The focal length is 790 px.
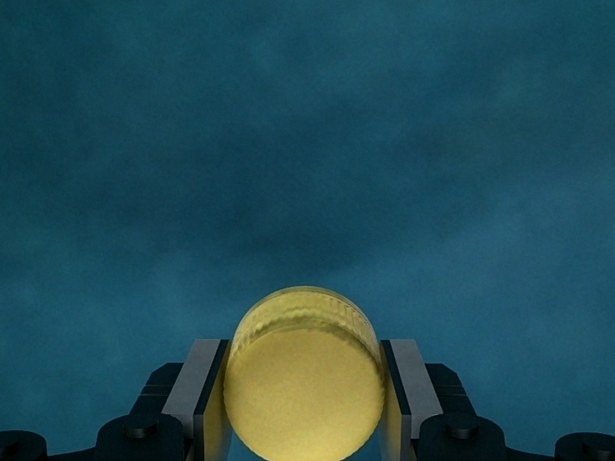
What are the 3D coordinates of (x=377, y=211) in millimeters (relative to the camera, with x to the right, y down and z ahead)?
(18, -5, 199)

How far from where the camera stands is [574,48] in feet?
0.599

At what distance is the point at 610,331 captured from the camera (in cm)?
20.2

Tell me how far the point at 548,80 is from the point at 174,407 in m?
0.118

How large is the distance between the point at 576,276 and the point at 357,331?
8.1 centimetres

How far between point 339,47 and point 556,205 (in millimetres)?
66

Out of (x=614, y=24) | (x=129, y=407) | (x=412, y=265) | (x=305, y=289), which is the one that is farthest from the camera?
(x=129, y=407)

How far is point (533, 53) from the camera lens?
7.24 inches

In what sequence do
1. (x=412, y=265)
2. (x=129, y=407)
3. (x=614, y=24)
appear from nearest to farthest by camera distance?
(x=614, y=24) < (x=412, y=265) < (x=129, y=407)

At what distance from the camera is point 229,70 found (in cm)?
19.3

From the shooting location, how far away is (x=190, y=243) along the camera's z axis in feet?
0.679

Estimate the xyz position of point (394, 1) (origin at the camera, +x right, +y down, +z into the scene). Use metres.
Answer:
(0.020, -0.054, 0.184)

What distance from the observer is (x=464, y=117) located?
0.190 metres

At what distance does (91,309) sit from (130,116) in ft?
0.180

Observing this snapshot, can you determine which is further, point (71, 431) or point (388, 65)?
point (71, 431)

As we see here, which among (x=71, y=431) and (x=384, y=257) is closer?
(x=384, y=257)

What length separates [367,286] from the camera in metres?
0.205

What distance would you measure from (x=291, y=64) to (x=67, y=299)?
3.51 inches

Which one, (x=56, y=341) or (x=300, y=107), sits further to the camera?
(x=56, y=341)

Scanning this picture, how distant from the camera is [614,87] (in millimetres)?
184

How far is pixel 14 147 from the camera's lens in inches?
8.05

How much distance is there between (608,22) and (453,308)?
0.079 m

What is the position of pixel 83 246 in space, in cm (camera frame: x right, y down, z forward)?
(-6.0, 0.4, 21.1)
